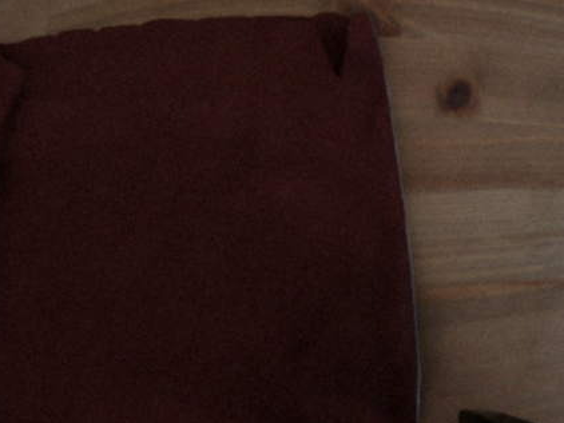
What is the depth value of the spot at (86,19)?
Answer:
Maybe 195 millimetres.
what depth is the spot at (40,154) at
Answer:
It's 181 millimetres away.
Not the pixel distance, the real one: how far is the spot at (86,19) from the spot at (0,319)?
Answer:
It comes to 171 millimetres.
